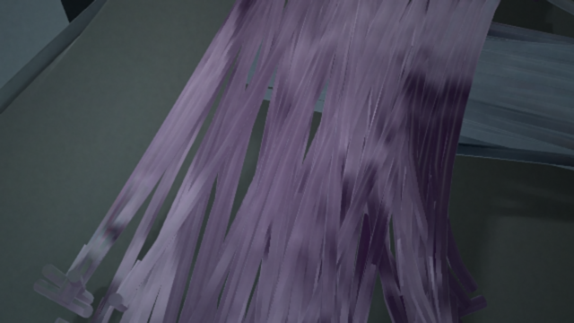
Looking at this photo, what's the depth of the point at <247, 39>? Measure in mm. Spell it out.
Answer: three hundred seven millimetres
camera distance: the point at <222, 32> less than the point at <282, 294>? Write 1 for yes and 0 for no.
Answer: 0
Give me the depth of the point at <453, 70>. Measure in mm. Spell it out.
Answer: two hundred eighty-one millimetres
